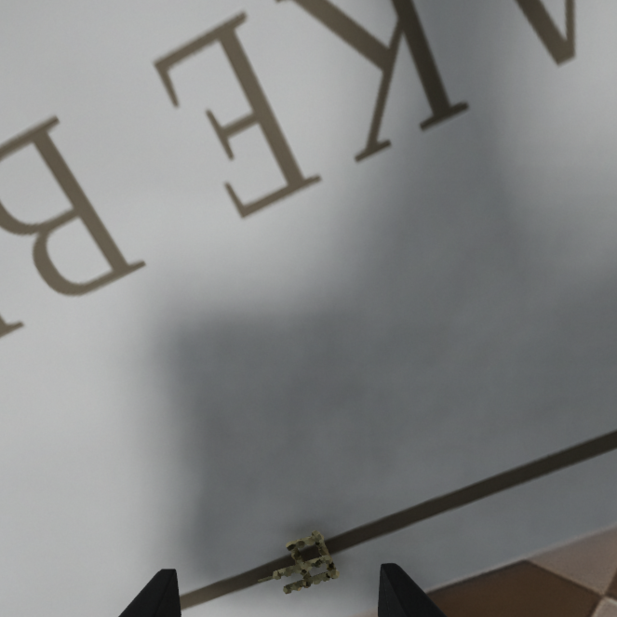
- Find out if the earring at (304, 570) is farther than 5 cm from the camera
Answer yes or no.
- Yes
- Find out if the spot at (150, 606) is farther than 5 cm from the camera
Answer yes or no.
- Yes
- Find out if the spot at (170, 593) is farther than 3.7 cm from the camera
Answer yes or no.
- Yes
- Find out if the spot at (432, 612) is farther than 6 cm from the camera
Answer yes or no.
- Yes
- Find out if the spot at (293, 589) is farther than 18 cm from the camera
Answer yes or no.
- No
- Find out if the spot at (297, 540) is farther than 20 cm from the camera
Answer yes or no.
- No
